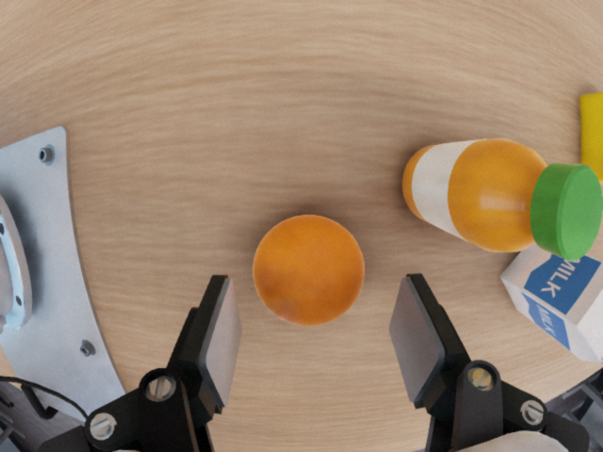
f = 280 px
Question: distance camera the surface at (252, 211)
Report lengths in inches.
Answer: 5.5 inches.

Question: How far sideways must you move the gripper to be aligned with the surface at (142, 123)? Report lengths in inches.
Answer: Left by 3.7 inches.

Question: How much space is there between your fingertips and the surface at (250, 147)? Report lengths in inches.
Answer: 3.2 inches.

Question: vertical gripper-frame offset to the surface at (252, 211)? Report lengths in inches.
Answer: Up by 0.7 inches.

Question: Looking down the gripper's axis, how far ahead of the tips is the surface at (142, 123)? Report lengths in inches.
Answer: 2.4 inches.

Question: If I wanted my jaws lined up with the surface at (252, 211), how far would I slide sideways? Report lengths in inches.
Answer: Left by 1.3 inches.

